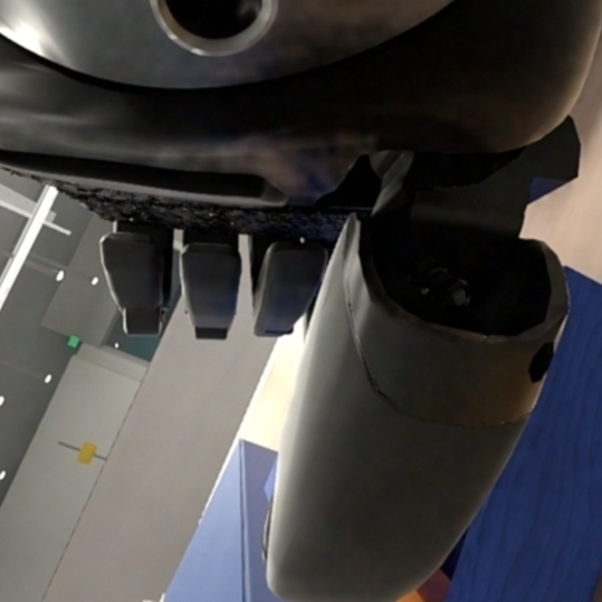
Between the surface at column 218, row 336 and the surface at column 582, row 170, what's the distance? 13.8cm
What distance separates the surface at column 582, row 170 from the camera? 14.6cm
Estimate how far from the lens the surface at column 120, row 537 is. 106.7cm
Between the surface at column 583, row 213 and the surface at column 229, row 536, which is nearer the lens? the surface at column 583, row 213
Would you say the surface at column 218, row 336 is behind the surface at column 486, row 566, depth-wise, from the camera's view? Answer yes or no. yes
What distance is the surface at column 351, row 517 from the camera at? 4.8cm
